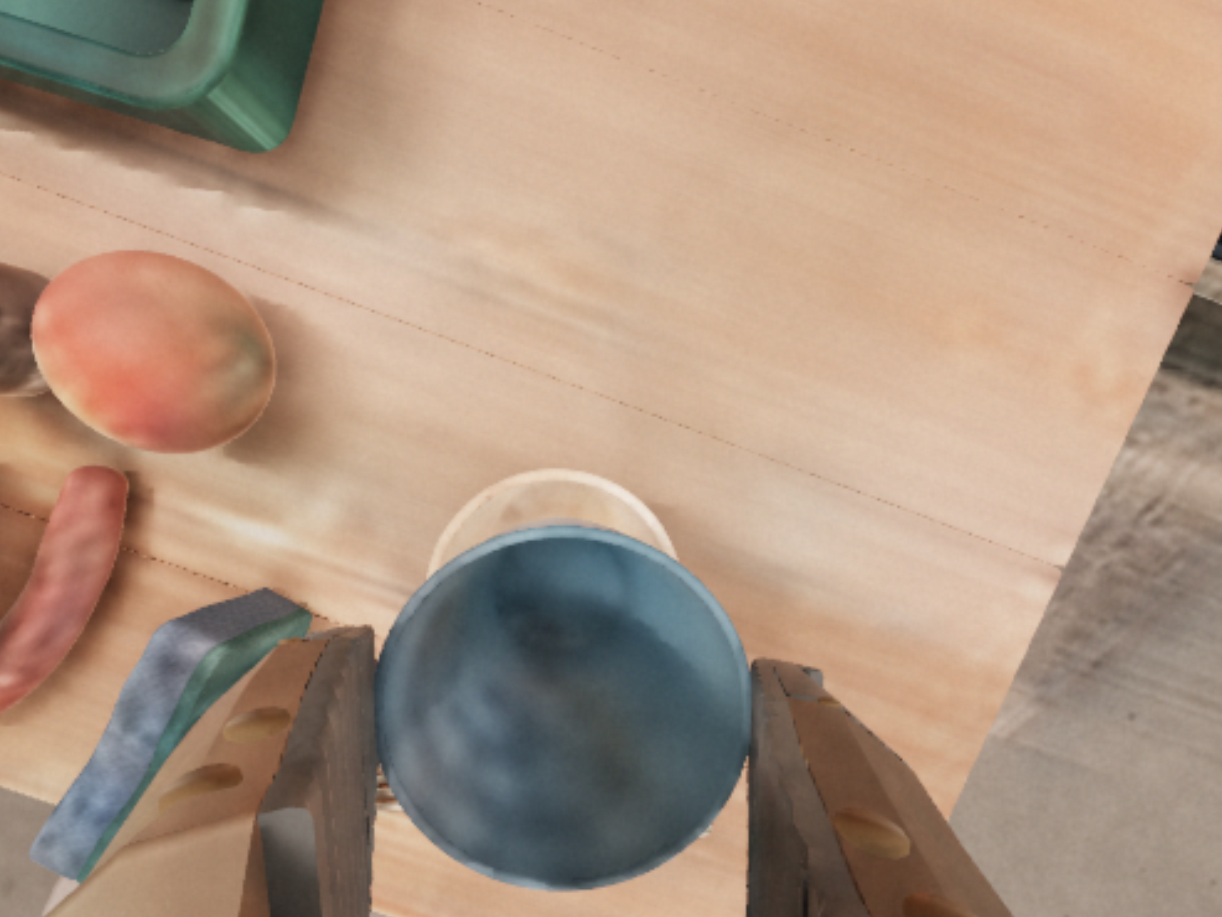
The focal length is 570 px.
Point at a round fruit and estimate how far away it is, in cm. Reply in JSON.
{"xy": [147, 360], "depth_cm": 20.1}
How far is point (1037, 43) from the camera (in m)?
0.26
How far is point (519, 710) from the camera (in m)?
0.17
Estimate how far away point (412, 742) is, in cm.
13.2
